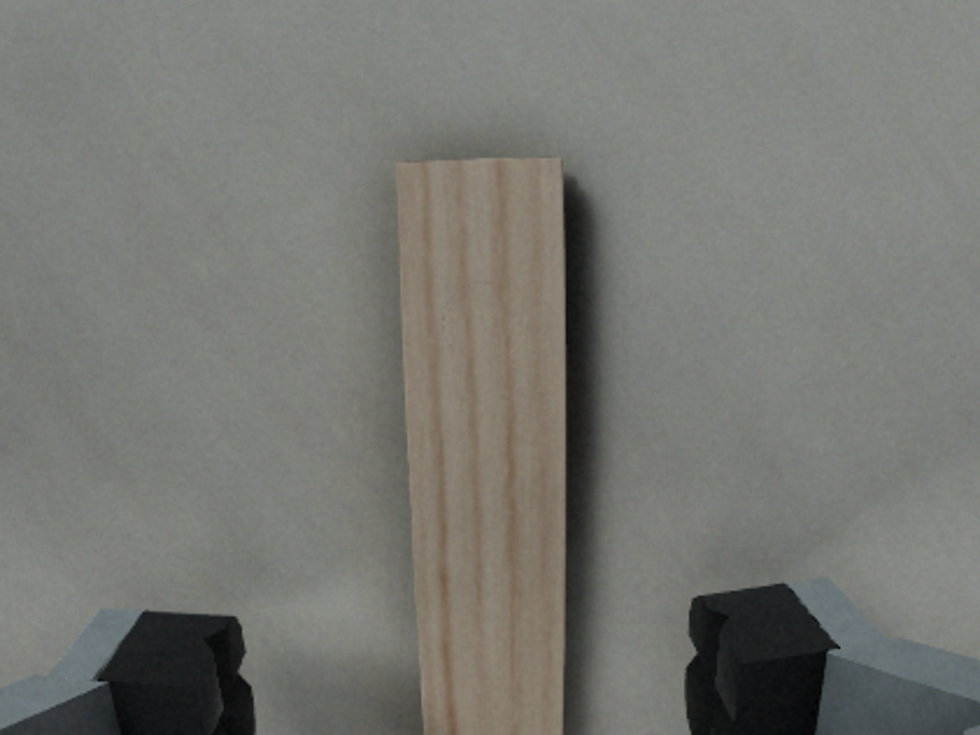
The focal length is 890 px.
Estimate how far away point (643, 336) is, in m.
0.102
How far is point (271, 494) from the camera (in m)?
0.103
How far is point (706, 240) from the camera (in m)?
0.101
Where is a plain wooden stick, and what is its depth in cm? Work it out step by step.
Position in the image: (506, 659)
Edges: (412, 518), (565, 513)
Size in pixels = √((565 − 412)² + (518 − 513)²) = 153 px
Real size ≈ 1.7 cm
Distance from the camera = focal length × real size / size in pixels = 890 × 1.7 / 153 = 9.9 cm
